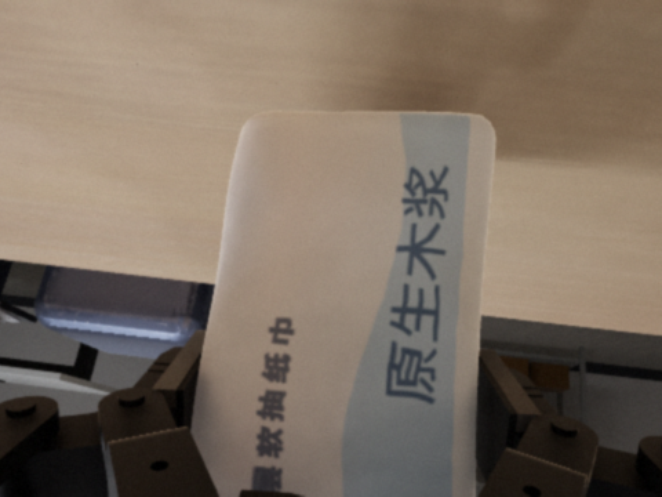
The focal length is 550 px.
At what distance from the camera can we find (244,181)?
134mm

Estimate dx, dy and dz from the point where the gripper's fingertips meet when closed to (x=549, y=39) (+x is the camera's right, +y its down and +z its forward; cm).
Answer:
(6.3, -9.8, 1.6)

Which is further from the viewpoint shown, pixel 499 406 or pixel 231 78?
pixel 231 78

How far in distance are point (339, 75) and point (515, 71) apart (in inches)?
2.35

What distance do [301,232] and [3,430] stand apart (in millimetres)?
70

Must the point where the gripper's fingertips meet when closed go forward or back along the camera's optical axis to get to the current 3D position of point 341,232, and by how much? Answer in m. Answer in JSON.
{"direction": "back", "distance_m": 0.020}

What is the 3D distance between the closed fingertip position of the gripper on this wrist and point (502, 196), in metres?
0.15

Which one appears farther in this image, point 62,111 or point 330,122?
point 62,111

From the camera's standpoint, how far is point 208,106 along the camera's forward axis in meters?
0.23

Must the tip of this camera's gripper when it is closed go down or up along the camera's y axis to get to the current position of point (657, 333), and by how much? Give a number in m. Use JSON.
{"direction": "down", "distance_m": 0.036}

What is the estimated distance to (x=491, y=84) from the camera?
0.621ft

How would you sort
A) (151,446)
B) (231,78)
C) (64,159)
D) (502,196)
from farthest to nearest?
(64,159)
(502,196)
(231,78)
(151,446)

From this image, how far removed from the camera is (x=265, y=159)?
0.441 ft

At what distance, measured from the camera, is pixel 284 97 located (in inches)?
8.34

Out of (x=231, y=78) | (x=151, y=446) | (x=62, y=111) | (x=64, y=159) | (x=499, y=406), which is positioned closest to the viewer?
(x=151, y=446)

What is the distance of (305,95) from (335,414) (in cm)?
13.0

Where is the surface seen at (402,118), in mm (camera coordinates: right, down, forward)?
(18, -32, 136)

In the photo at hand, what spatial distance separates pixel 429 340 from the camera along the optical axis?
0.12 metres

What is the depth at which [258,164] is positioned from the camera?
0.441ft

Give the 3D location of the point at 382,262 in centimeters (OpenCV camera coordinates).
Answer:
(1.2, 0.3, 12.8)

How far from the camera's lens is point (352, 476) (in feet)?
0.39

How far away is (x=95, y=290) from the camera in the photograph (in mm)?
643

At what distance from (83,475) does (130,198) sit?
0.812 feet

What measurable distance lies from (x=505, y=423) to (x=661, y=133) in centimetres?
14.7

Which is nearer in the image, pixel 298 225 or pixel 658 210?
pixel 298 225

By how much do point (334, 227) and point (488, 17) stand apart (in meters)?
0.08

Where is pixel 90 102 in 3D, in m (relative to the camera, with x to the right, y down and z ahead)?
(-0.102, -0.062, 0.234)
